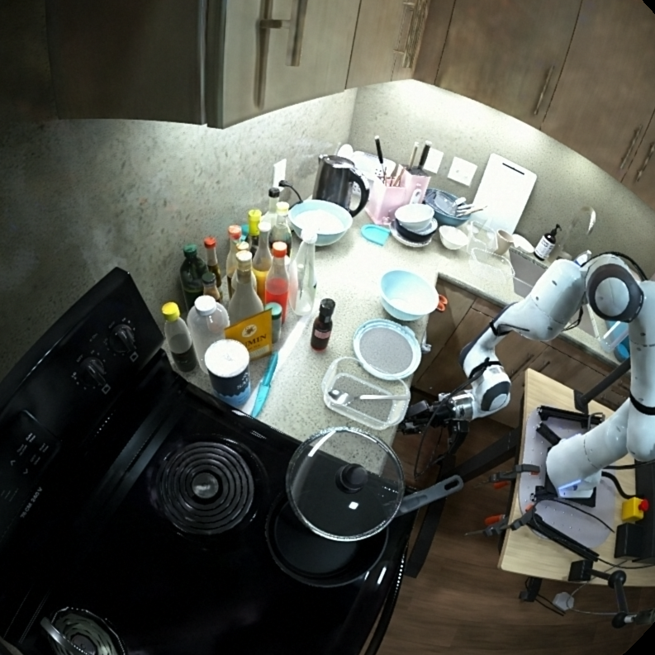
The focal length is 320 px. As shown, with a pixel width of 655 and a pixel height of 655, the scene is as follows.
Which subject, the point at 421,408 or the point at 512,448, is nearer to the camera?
the point at 421,408

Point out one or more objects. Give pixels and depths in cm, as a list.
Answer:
- light blue bowl [408, 305]: 96.1 cm
- clear plastic container [339, 373]: 76.6 cm

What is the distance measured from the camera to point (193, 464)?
0.518 meters

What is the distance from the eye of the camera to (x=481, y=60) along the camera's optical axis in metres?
0.738

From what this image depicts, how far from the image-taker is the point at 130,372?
1.496 feet

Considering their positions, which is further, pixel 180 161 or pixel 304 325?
pixel 304 325

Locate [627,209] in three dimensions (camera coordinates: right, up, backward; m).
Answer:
(1.534, 0.572, -1.021)

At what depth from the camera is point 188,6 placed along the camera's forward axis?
12.9 centimetres

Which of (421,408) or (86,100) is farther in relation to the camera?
(421,408)

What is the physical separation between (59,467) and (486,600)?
5.985ft

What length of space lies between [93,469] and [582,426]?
4.439 feet

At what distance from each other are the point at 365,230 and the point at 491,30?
935 mm

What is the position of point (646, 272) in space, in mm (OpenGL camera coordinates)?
(1835, 290, -1147)

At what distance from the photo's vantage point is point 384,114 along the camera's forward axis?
1.278 metres

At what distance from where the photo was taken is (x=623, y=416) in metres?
0.507

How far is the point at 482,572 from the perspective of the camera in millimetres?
1143

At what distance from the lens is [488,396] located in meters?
0.704

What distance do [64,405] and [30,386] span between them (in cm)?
6.5
